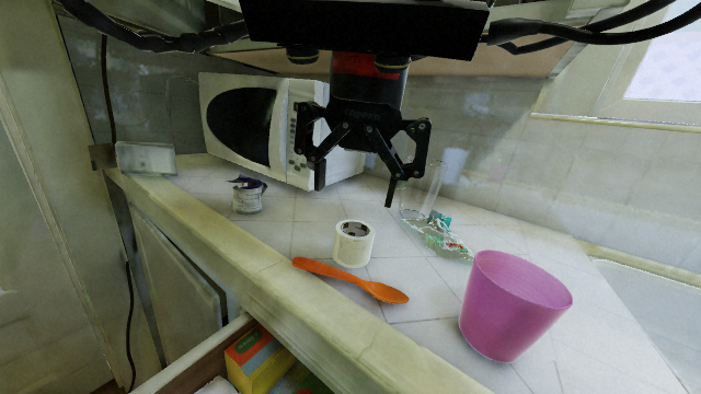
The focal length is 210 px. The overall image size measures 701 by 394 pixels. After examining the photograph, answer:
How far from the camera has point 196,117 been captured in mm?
710

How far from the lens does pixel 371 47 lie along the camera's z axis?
118mm

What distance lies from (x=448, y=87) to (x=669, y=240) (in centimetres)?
56.3

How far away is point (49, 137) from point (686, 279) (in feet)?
4.50

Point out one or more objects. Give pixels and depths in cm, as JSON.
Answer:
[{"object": "pink plastic cup", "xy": [506, 284], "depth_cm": 23.5}, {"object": "orange spoon", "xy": [312, 265], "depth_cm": 28.2}, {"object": "cabinet door", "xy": [175, 291], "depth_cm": 48.8}, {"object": "tape roll", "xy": [351, 244], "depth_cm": 28.6}]

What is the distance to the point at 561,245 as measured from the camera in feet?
1.49

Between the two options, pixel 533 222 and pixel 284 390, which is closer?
pixel 284 390

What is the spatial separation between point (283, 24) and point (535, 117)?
0.61 m

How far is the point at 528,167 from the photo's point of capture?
52.6 cm

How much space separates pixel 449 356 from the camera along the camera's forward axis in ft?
0.67

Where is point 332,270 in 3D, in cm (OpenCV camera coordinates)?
(-2.3, 9.6, 27.5)

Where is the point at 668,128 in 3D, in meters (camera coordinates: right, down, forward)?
(0.601, -0.129, 0.401)

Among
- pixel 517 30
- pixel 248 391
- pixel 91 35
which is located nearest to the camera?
pixel 517 30

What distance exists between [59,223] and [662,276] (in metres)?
1.37

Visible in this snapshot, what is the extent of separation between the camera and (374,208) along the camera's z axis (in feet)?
1.66

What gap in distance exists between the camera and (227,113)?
58.2 cm

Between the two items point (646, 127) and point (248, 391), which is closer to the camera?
point (248, 391)

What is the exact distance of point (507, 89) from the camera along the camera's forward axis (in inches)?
20.18
